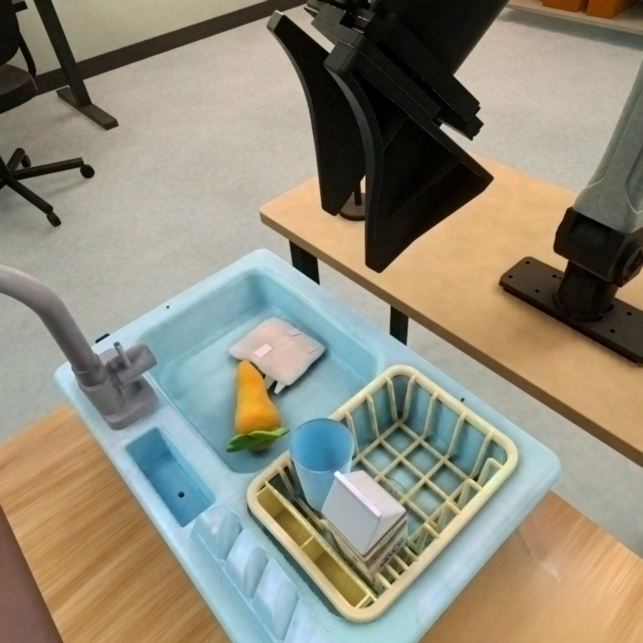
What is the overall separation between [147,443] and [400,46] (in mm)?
373

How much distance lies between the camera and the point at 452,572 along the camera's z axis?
0.353 meters

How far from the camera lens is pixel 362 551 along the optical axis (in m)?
0.317

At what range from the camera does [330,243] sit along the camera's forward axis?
79.2cm

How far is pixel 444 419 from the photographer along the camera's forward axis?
46.0 centimetres

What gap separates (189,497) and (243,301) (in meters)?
0.235

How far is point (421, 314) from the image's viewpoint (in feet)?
2.226

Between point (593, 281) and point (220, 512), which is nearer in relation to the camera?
point (220, 512)

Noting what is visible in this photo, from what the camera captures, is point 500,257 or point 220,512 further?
point 500,257

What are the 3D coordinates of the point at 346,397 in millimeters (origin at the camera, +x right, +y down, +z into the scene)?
(25, 77, 525)

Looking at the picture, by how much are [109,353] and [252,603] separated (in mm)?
272

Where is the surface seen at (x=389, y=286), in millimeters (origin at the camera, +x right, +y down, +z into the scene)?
(94, -49, 718)

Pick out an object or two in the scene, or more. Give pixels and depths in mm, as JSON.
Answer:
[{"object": "orange carrot", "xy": [266, 421], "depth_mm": 465}, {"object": "yellow dish rack", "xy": [353, 596], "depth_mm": 378}, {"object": "grey toy faucet knob", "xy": [127, 368], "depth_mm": 435}, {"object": "grey toy faucet spout", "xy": [80, 356], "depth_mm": 398}]

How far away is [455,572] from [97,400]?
0.307 metres

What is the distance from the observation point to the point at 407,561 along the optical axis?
411 mm

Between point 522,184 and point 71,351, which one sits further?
point 522,184

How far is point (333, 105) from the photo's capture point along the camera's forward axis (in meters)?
0.315

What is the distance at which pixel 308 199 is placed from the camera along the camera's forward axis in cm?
88.1
